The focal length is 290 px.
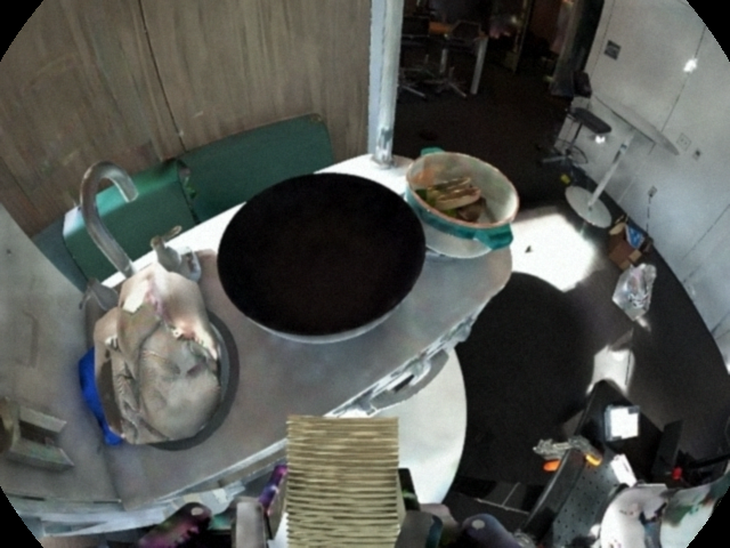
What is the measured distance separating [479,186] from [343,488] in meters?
0.342

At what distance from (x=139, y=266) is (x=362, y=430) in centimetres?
37.0

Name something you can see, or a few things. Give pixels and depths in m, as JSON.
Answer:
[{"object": "clear box", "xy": [622, 421], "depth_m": 0.399}, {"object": "black bowl", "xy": [293, 282], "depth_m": 0.275}, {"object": "beige oval ring", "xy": [443, 202], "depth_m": 0.290}]

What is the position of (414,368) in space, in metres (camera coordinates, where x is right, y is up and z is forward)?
(0.054, -0.102, 0.302)

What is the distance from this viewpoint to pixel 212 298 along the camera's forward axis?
0.295 meters

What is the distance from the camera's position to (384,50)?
287mm

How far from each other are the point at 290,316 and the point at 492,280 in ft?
0.744

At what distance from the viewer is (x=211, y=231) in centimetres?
35.2

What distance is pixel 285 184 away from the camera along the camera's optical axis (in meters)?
0.270

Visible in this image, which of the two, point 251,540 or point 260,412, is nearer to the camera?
point 251,540

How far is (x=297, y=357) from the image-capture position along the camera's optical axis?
0.859 feet

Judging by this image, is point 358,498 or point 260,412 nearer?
point 358,498

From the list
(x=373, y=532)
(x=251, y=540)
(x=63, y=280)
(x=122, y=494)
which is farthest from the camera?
(x=63, y=280)

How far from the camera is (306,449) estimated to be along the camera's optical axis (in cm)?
13.0

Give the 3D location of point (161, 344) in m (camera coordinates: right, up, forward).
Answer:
(-0.177, -0.061, 0.205)

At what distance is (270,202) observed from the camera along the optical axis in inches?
10.68

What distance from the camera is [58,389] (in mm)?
159

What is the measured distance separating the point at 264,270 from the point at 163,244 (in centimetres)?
12.6
